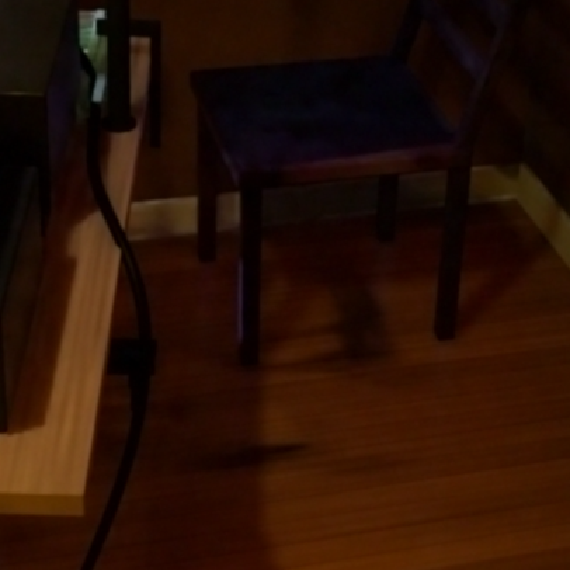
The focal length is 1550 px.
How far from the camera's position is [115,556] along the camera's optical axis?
2.644 m

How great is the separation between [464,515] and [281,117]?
2.844 feet

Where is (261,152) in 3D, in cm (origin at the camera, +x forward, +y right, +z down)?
(293.7, -4.4, -25.2)

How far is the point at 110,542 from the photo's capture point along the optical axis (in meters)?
2.673

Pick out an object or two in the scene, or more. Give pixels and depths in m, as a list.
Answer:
- chair [317,145]: 2.967 m

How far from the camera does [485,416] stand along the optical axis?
300.1 centimetres

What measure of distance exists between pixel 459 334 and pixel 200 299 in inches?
21.99

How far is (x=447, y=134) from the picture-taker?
118.92 inches

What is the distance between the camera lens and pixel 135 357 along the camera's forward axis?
2.905 metres

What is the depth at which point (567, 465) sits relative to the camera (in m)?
2.881

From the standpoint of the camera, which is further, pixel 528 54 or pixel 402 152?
pixel 528 54

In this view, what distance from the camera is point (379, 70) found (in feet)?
10.697

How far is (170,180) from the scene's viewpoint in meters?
3.488

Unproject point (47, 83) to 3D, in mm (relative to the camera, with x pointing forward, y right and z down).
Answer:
(1928, -297, -252)

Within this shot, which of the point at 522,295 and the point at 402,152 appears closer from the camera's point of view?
the point at 402,152

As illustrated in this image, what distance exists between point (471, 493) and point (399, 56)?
3.274 ft

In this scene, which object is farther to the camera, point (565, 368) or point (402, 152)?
point (565, 368)

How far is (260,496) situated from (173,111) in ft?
3.270
